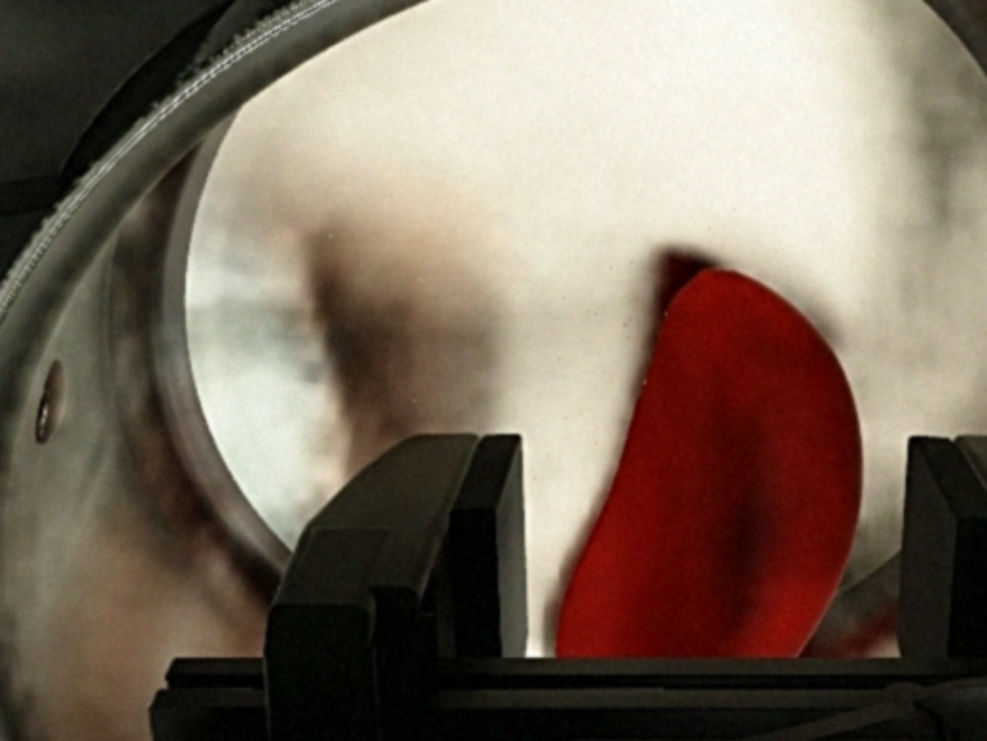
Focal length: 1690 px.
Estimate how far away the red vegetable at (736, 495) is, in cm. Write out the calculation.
True size: about 2.9 cm
Opposite edges: (621, 455), (854, 537)
Size in the image = sqrt((854 - 621)^2 + (537 - 455)^2) = 247 px
Distance from the camera = focal length * true size / size in the image = 1690 * 2.9 / 247 = 19.8 cm
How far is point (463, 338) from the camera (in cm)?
19.7
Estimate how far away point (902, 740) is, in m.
0.127
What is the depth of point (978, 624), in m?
0.160
